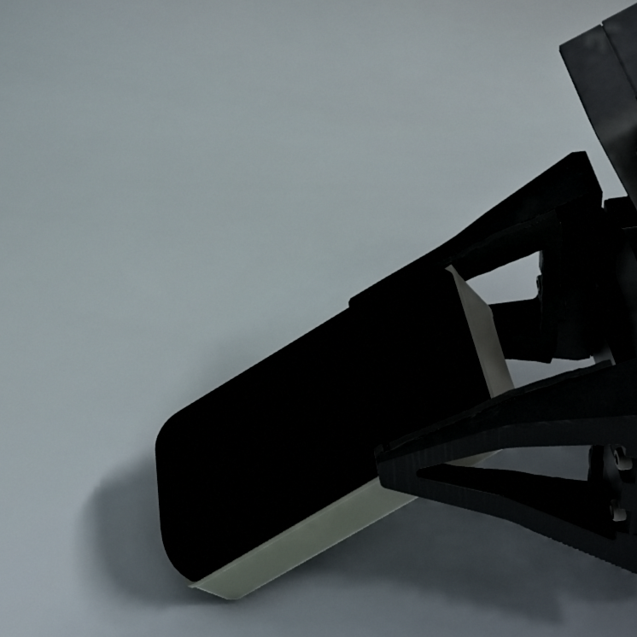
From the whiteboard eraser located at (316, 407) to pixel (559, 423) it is 2.7 inches.
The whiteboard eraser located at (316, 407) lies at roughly 13.9 inches from the camera.
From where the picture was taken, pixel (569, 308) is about 15.6 inches away.
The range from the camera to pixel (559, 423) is 12.6 inches.
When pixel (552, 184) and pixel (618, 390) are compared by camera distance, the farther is pixel (552, 184).
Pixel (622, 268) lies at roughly 14.2 inches from the camera.
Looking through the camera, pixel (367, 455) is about 13.6 inches away.
